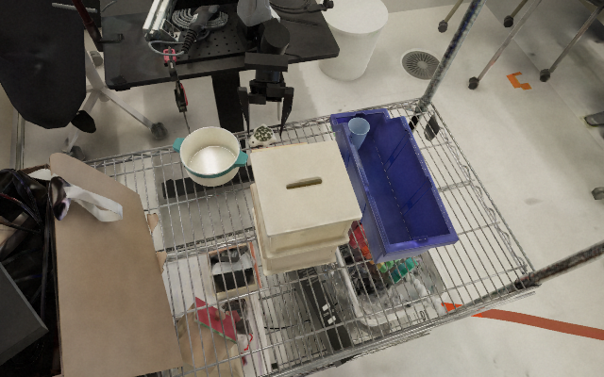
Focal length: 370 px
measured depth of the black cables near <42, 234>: 54 centimeters
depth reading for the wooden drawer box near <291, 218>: 56 centimeters
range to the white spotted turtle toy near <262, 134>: 87 centimeters
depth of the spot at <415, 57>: 214 centimeters
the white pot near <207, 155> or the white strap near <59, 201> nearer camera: the white strap
